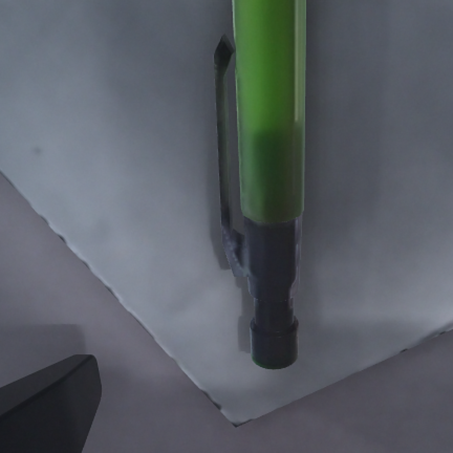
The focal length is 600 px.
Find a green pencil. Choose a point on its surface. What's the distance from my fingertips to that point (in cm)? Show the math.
Where the fingertips would meet: pixel (293, 368), depth: about 12.1 cm
Green pencil: pixel (280, 90), depth: about 10.2 cm
Forward = object depth - fingertip depth = 10.2 - 12.1 = -1.9 cm
Right of the fingertips: about -0.1 cm
Down from the fingertips: about -5.2 cm
Distance = sqrt(forward^2 + right^2 + down^2) = sqrt((-1.9)^2 + (-0.1)^2 + (-5.2)^2) = 5.5 cm
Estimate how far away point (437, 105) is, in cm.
11.4
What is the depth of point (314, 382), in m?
0.14
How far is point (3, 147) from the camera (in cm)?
11.8
